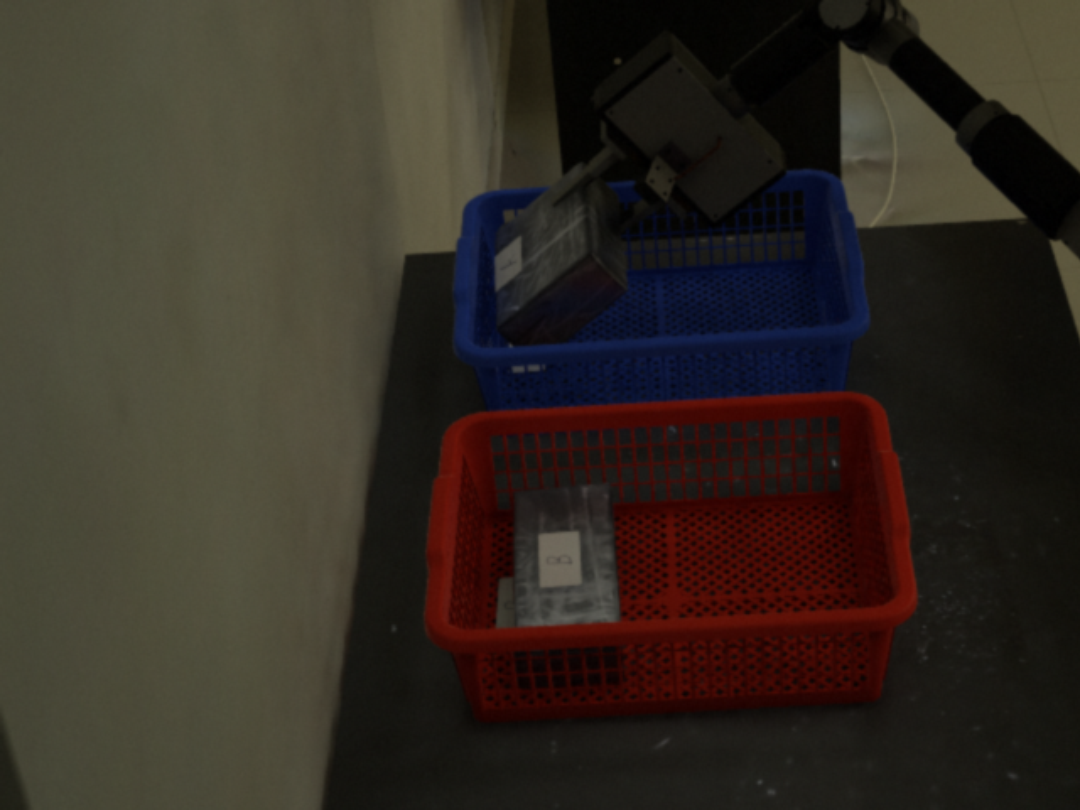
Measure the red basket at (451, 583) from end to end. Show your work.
Physical size: about 34.0 cm
Edges: (428, 570), (909, 543)
Size in pixels = sqrt((909 - 428)^2 + (570 - 543)^2) = 482 px
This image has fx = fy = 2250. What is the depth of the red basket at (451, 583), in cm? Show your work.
Depth = focal length * physical size / size in pixels = 2250 * 34.0 / 482 = 158.7 cm
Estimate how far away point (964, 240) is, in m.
2.099
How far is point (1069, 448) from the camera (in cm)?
182.8
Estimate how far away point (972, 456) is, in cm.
182.7
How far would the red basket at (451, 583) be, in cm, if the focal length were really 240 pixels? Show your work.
Depth = focal length * physical size / size in pixels = 240 * 34.0 / 482 = 16.9 cm
